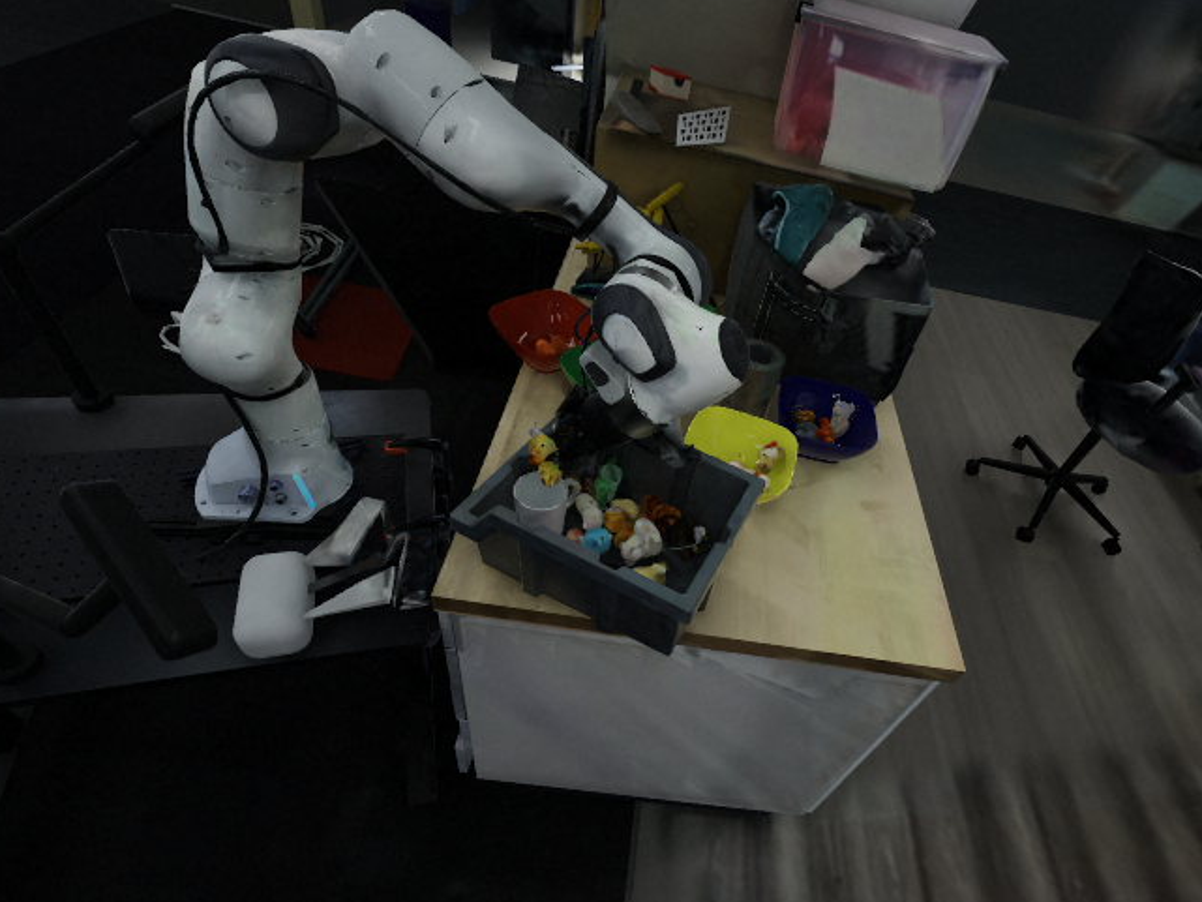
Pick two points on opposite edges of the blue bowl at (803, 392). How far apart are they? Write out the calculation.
Real size ~ 19.8 cm
Edges: (778, 412), (877, 432)
Apparent size = sqrt((877 - 778)**2 + (432 - 412)**2) = 101 px
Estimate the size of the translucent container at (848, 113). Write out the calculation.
Real size ~ 42.5 cm
Edges: (785, 70), (976, 120)
Apparent size = sqrt((976 - 785)**2 + (120 - 70)**2) = 197 px
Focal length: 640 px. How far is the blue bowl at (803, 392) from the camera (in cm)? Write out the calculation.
Depth = focal length * real size / apparent size = 640 * 19.8 / 101 = 125.5 cm
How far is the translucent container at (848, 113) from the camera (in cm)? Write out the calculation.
Depth = focal length * real size / apparent size = 640 * 42.5 / 197 = 138.1 cm
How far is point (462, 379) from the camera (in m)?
2.570
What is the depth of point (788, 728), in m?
1.237
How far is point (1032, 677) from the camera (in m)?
2.108
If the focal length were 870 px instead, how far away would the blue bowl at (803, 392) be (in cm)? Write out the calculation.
Depth = focal length * real size / apparent size = 870 * 19.8 / 101 = 170.6 cm
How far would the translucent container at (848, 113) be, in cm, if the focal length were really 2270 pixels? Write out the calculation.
Depth = focal length * real size / apparent size = 2270 * 42.5 / 197 = 489.7 cm
